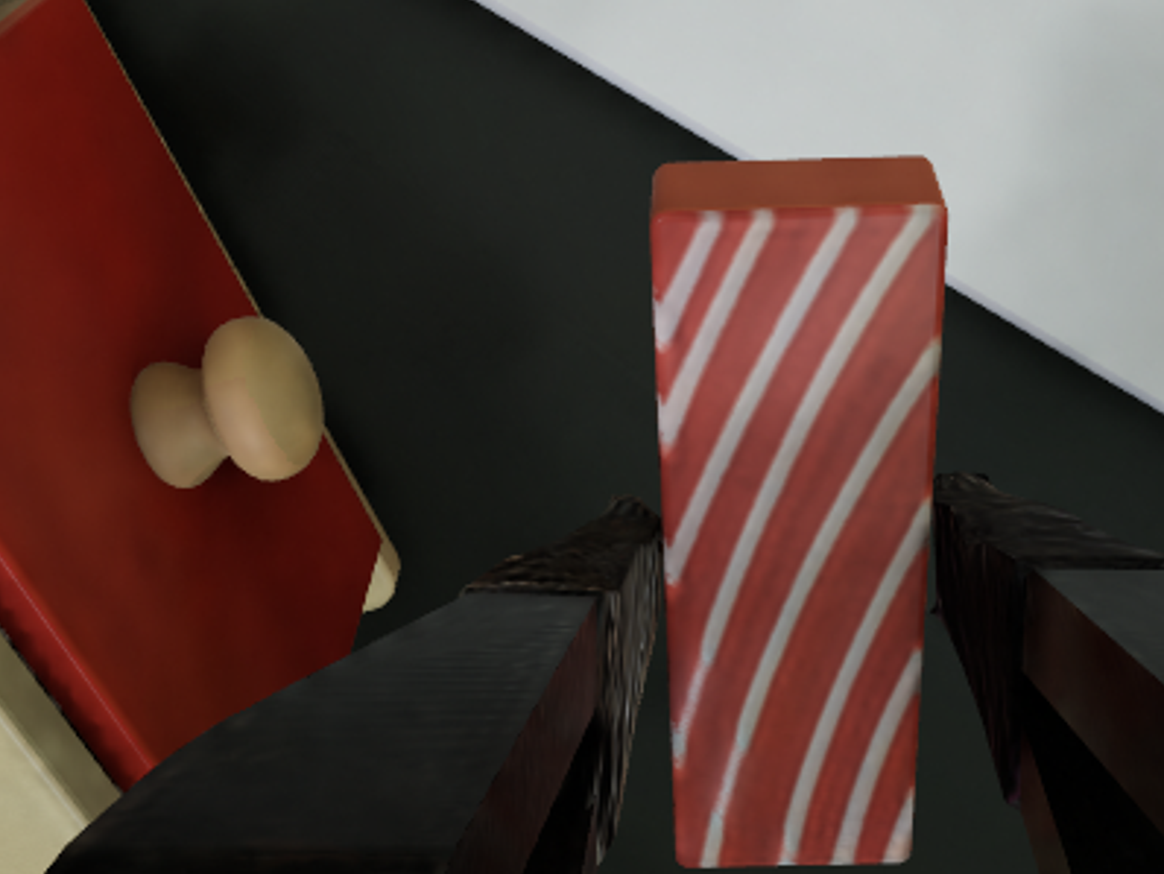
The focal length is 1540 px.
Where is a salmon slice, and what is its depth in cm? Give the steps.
Pixel: (770, 328)
Opposite edges: (661, 514), (929, 508)
Apparent span = sqrt((929 - 661)**2 + (514 - 508)**2) = 268 px
True span ~ 2.4 cm
Depth = focal length * true span / apparent span = 1540 * 2.4 / 268 = 13.8 cm
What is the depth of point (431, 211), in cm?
26.9
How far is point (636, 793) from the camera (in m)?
0.339
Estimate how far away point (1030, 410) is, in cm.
29.3
